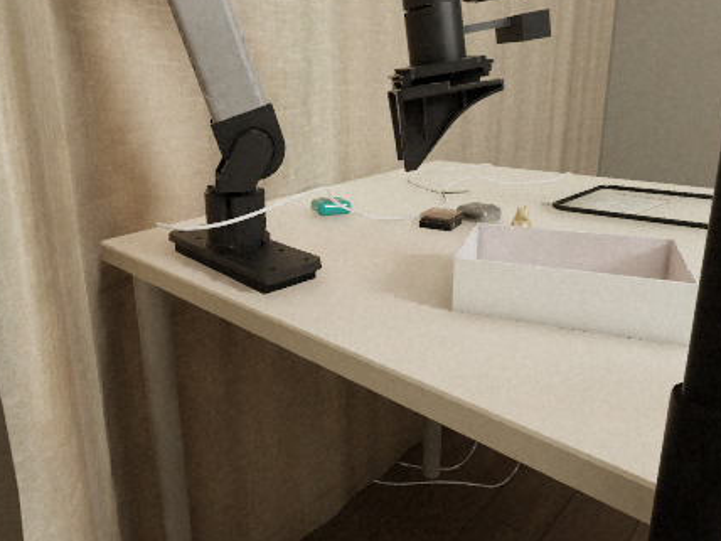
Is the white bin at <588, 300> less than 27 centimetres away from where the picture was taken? No.
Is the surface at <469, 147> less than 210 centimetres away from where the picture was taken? Yes.
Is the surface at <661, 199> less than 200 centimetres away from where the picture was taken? Yes.
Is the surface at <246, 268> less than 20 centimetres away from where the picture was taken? No.
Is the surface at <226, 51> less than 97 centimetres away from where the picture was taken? Yes.
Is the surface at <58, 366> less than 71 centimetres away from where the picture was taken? Yes.
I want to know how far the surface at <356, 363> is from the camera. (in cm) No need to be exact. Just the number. 41
